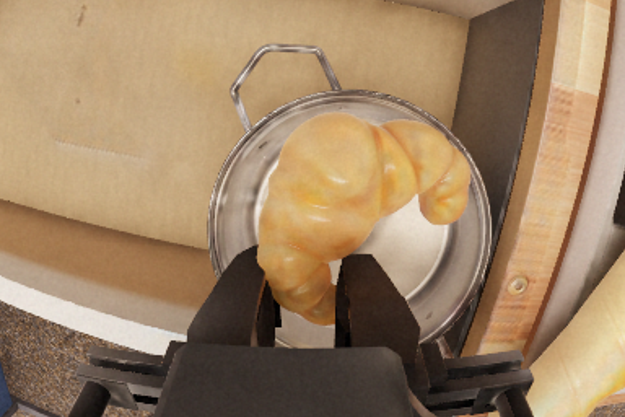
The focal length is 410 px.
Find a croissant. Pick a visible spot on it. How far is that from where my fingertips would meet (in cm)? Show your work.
Where the fingertips would meet: at (306, 282), depth: about 11.6 cm
Croissant: at (318, 194), depth: about 9.1 cm
Ahead = object depth - fingertip depth = 9.1 - 11.6 = -2.5 cm
Right of the fingertips: about 0.4 cm
Down from the fingertips: about -2.7 cm
Total distance = sqrt(ahead^2 + right^2 + down^2) = sqrt((-2.5)^2 + 0.4^2 + (-2.7)^2) = 3.7 cm
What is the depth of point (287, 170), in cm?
9.6
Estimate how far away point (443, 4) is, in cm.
17.8
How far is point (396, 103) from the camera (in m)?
0.14
